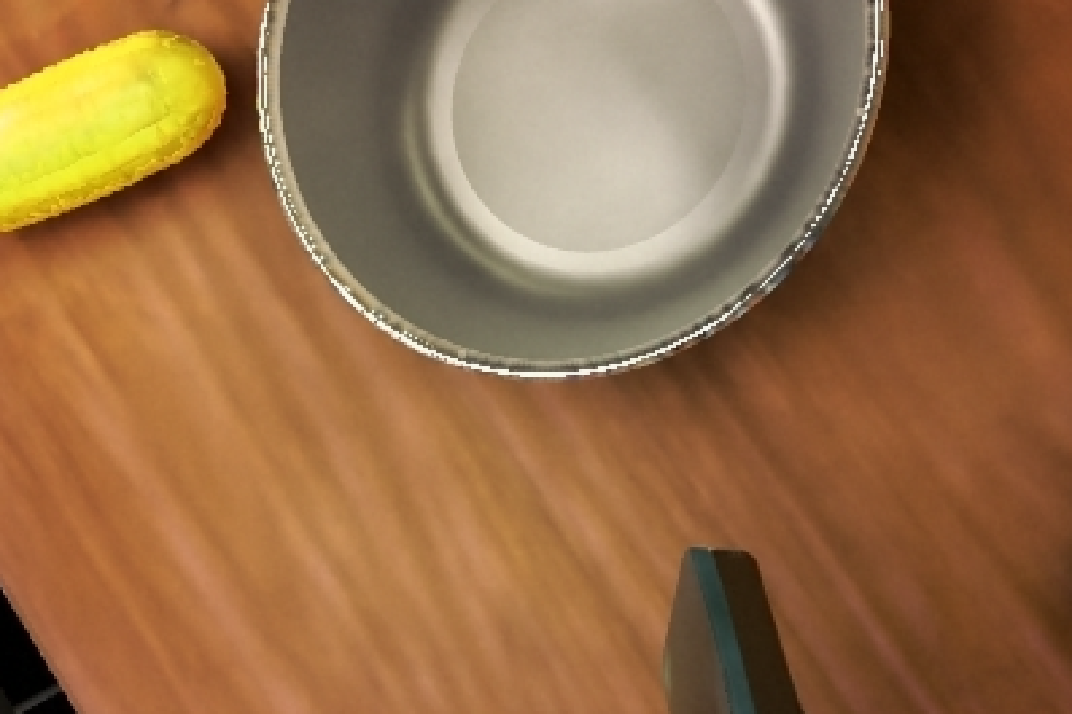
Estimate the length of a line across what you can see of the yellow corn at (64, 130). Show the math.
Actual span: about 3.2 cm
Edges: (40, 73), (94, 199)
Span in pixels = sqrt((94 - 40)^2 + (199 - 73)^2) = 137 px
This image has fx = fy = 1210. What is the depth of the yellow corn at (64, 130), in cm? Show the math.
Distance = focal length * actual span / span in pixels = 1210 * 3.2 / 137 = 28.3 cm
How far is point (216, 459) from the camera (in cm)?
31.4
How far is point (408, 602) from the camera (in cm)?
29.8
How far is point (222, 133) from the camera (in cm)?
30.5
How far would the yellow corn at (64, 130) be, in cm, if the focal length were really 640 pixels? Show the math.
Distance = focal length * actual span / span in pixels = 640 * 3.2 / 137 = 14.9 cm
